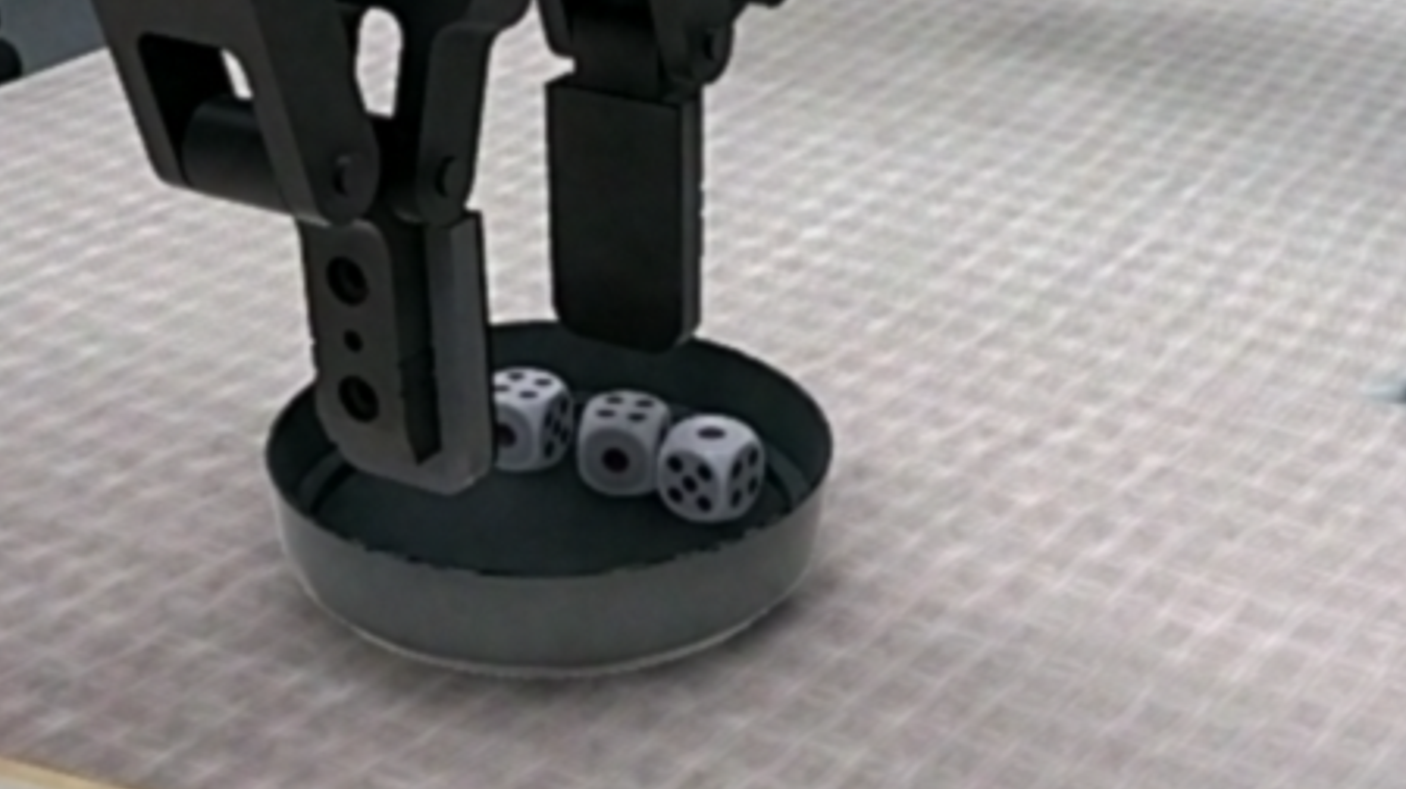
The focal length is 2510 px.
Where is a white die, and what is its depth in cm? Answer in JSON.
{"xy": [712, 486], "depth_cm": 36.7}
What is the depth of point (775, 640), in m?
0.35
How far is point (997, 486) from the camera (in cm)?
39.3
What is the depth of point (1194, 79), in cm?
56.7
